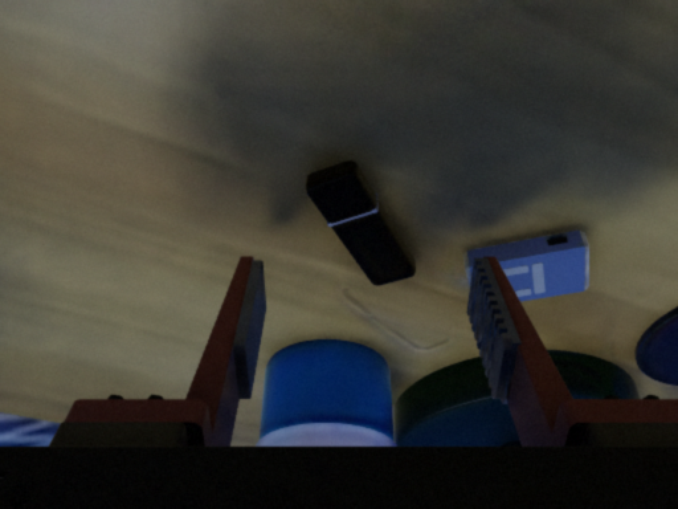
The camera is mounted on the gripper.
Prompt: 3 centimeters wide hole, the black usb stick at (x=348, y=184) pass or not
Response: yes

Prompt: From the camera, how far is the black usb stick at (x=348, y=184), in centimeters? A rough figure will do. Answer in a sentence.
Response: Along the camera's viewing axis, the black usb stick at (x=348, y=184) is 19 centimeters out.

